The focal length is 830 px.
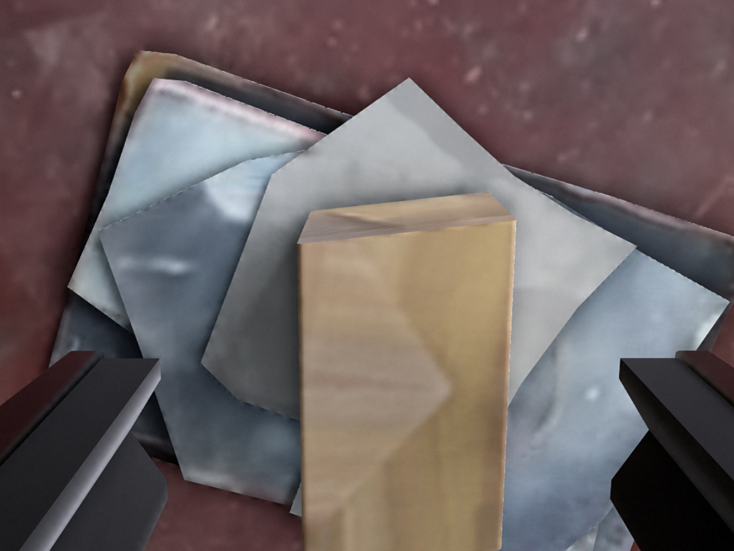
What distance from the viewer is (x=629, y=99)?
150 millimetres

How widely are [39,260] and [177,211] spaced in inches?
1.27

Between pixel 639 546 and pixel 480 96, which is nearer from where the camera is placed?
pixel 639 546

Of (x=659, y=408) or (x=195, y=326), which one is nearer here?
(x=659, y=408)

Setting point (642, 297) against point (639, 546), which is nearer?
point (639, 546)

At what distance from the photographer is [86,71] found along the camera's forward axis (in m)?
0.149

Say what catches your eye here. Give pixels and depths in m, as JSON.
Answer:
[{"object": "small tan wooden block", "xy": [448, 282], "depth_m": 0.115}]

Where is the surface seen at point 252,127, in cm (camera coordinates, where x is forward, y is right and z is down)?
(14.4, -2.0, -2.6)

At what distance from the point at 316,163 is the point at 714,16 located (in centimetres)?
7.5

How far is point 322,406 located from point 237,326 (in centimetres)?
3.4

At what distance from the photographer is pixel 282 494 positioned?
0.157 m

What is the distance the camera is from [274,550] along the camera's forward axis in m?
0.170

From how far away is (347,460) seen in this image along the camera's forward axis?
0.400 feet

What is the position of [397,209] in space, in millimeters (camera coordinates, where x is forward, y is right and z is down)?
(133, 5, -10)

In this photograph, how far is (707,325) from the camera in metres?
0.150

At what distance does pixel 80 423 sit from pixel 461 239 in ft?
0.179

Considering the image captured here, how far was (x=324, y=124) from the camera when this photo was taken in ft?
0.480

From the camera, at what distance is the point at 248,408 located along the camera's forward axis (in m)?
0.153
